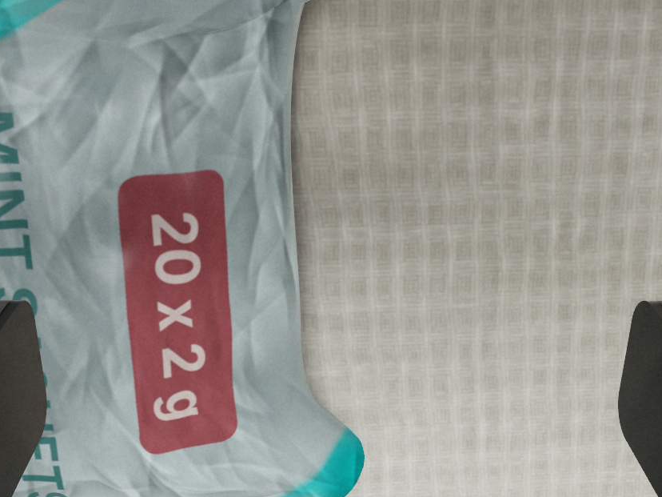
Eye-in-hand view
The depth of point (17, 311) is 11.0 centimetres.
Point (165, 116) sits 20.2 centimetres from the camera.
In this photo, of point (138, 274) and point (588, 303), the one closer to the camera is point (138, 274).
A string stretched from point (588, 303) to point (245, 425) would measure 11.1 centimetres.
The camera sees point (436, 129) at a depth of 23.4 centimetres.
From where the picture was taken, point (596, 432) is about 27.2 centimetres away.
